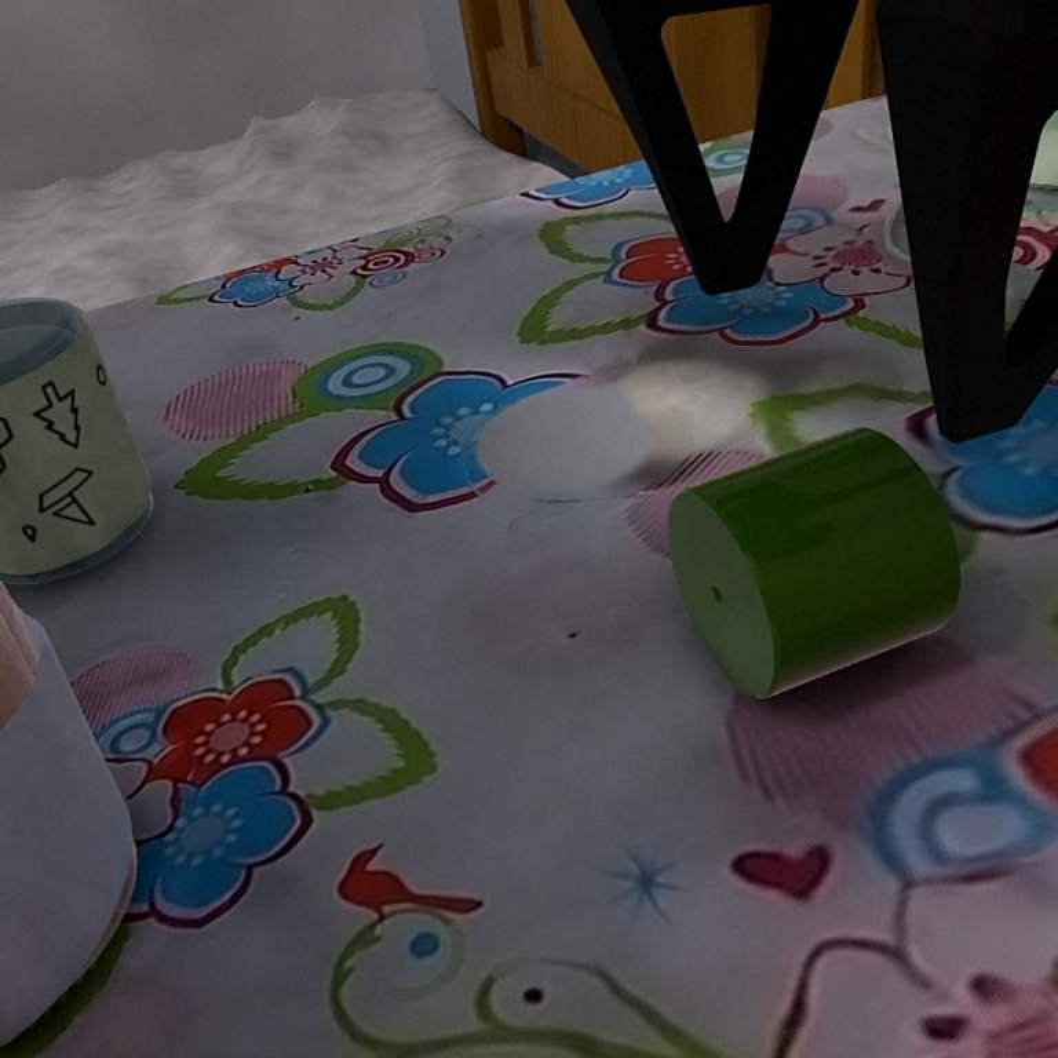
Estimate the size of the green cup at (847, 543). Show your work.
Actual size ~ 6.5 cm
Endpoints: (686, 608), (943, 506)
Size in the image = sqrt((943 - 686)**2 + (608 - 506)**2) = 277 px
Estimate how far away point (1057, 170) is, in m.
0.438
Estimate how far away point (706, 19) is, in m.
0.934
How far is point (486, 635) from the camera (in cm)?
26.8
